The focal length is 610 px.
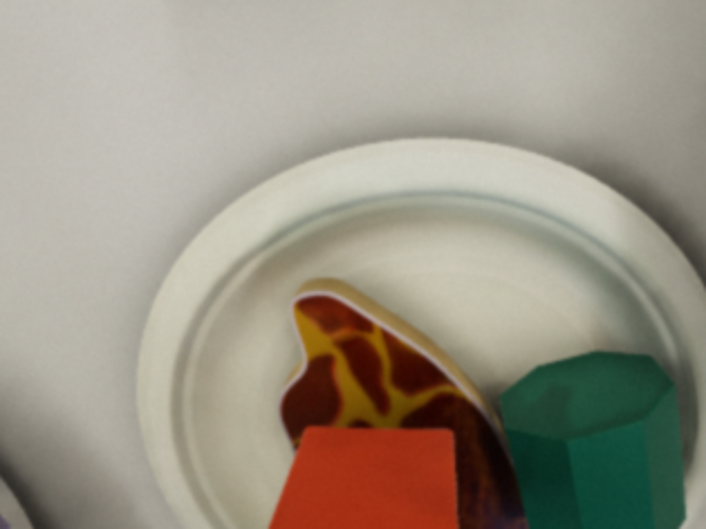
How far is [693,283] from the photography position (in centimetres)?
12.0

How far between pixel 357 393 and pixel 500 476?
0.138 ft

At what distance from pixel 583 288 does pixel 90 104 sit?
0.435ft

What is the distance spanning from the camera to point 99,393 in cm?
17.2

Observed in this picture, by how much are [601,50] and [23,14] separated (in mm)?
152

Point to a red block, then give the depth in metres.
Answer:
[382,512], 0.091 metres

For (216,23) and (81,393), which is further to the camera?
(81,393)

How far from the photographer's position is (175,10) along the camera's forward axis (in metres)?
0.14

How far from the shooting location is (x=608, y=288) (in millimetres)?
132

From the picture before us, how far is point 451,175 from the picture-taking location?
0.12 metres

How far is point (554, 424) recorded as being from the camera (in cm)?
11.7

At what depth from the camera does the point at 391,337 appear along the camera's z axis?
0.445ft

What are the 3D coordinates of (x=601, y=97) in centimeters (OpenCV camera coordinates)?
(5.7, -3.8, 12.9)

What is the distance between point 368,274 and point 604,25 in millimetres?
81

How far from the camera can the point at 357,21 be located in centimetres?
13.3

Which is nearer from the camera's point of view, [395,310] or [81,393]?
[395,310]

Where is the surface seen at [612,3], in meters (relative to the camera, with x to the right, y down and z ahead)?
(0.058, -0.060, 0.122)
